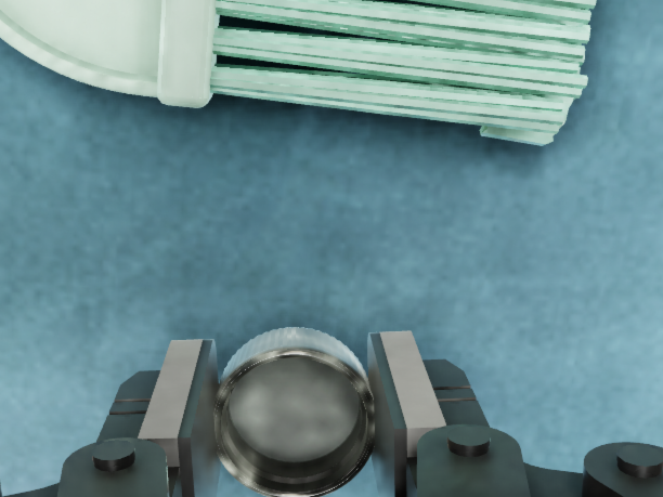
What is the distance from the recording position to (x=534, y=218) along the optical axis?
0.173 metres

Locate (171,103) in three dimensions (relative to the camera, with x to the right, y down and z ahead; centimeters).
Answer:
(-2.5, -2.3, 15.3)

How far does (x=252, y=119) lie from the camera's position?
0.166m

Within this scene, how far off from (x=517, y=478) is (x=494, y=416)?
7.7 centimetres

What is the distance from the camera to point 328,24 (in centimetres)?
15.2

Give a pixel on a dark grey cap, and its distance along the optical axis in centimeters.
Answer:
(263, 415), 15.9 centimeters

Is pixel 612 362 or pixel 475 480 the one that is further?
pixel 612 362

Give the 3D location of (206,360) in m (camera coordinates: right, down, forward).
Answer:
(-0.019, 0.017, 0.144)

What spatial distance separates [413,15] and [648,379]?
82 millimetres

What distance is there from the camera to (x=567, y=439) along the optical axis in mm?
185

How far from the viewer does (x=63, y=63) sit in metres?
0.152

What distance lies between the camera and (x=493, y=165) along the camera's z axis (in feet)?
0.557

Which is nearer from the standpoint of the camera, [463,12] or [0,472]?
[463,12]

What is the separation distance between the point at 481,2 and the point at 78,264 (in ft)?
0.270

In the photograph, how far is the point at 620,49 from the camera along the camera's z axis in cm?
16.5

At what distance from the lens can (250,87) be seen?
6.05 inches

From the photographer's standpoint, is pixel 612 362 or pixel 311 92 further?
pixel 612 362

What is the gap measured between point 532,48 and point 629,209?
0.124 ft
